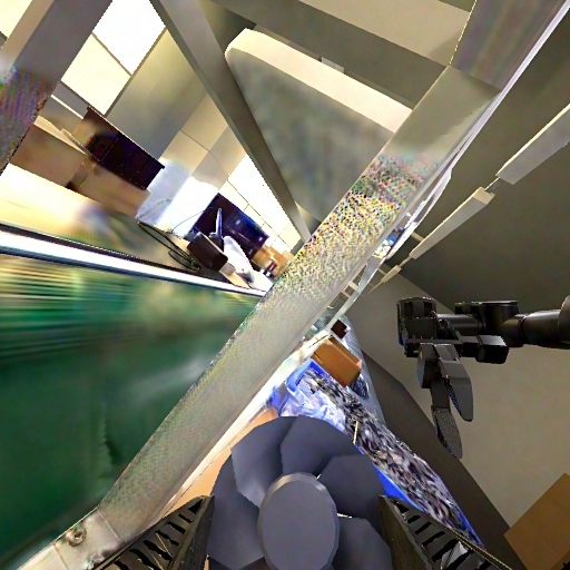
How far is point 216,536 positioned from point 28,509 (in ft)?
0.74

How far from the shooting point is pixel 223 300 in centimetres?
95.6

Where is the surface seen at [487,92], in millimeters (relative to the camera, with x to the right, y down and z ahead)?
(133, -126, 166)

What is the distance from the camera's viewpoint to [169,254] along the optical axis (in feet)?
3.02

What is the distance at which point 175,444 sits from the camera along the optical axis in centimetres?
19.6

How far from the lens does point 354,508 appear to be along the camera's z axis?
0.08 m

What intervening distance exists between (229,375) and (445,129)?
23.0 centimetres

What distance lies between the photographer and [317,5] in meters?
0.20

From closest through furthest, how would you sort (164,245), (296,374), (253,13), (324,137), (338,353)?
(253,13), (324,137), (296,374), (338,353), (164,245)

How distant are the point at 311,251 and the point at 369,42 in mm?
173

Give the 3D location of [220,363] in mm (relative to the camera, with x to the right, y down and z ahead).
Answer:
(-49, 60, 193)

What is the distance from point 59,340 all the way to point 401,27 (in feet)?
1.58

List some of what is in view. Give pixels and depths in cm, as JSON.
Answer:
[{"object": "blue plastic bin", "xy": [298, 396], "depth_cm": 47.8}]

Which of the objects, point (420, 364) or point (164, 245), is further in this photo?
point (164, 245)

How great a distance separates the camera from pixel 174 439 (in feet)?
0.64

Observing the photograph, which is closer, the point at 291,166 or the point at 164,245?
the point at 291,166

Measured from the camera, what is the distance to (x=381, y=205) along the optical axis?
0.572ft

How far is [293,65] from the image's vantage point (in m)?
0.41
